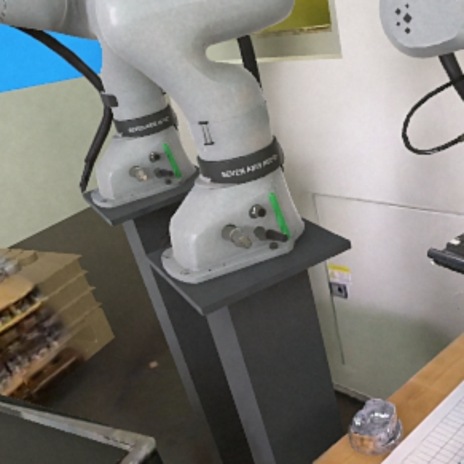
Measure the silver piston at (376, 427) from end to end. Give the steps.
True size ≈ 7.7 cm
Opposite edges: (349, 427), (401, 427)
Size in pixels = 401 - 349 = 52 px
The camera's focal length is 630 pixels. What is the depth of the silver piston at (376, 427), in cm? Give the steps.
Distance = focal length × true size / size in pixels = 630 × 7.7 / 52 = 93.3 cm
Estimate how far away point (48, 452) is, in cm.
121.4
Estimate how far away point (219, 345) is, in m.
1.047
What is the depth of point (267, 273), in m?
0.859
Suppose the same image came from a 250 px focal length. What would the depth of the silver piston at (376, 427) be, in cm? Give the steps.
Distance = focal length × true size / size in pixels = 250 × 7.7 / 52 = 37.0 cm
